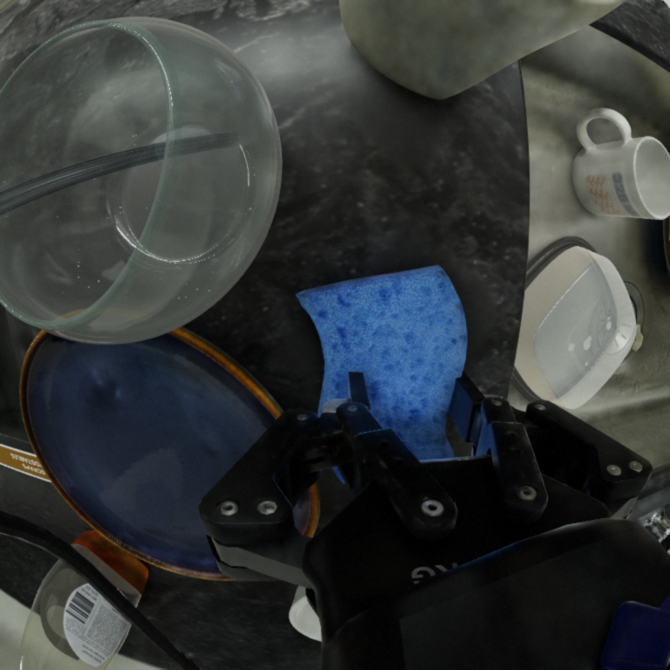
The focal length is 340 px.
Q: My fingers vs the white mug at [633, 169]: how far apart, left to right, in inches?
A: I'd say 9 inches to the right.
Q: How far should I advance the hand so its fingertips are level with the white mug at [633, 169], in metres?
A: The white mug at [633, 169]: 0.07 metres.
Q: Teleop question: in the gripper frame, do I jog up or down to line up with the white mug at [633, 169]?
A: Shift up.
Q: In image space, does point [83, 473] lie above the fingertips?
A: No.
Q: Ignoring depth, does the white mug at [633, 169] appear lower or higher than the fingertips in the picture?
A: In the picture, the white mug at [633, 169] appears higher than the fingertips.
